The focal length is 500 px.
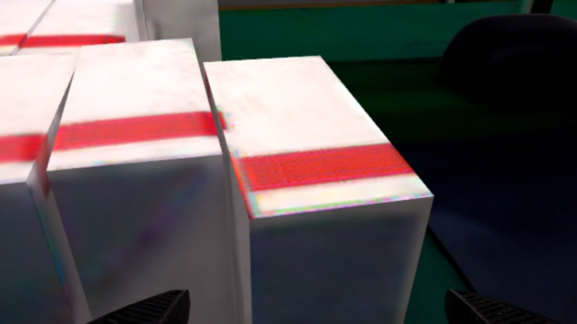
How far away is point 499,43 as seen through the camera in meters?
0.804

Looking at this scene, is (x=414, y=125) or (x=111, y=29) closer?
(x=111, y=29)

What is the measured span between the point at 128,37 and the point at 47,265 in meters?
0.191

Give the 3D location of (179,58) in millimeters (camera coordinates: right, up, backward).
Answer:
(-57, 54, -264)

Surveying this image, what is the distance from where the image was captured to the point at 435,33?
3.680ft

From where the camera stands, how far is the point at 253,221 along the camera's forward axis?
5.92 inches

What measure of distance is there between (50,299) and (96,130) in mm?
73

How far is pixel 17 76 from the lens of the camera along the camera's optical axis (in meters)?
0.254

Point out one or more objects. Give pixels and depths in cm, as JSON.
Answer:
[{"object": "white box", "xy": [141, 219], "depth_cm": 19.2}]

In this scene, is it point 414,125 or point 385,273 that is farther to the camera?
point 414,125

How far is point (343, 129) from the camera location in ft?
0.651

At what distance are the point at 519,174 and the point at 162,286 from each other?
543mm

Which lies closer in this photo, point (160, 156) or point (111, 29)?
point (160, 156)

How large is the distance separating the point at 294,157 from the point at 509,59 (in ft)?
2.377

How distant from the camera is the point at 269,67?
0.251 meters

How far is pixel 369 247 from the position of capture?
168 mm

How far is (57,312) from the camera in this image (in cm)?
21.1

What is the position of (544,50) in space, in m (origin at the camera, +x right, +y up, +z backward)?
(0.407, 0.177, -0.798)
